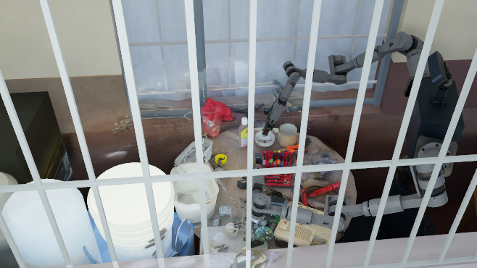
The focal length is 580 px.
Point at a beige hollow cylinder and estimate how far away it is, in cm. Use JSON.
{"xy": [284, 135], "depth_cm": 272.7}
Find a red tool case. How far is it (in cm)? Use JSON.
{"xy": [285, 181], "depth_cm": 260.5}
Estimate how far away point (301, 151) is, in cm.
164.5
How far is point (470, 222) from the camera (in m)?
3.483
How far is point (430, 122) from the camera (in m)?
2.139
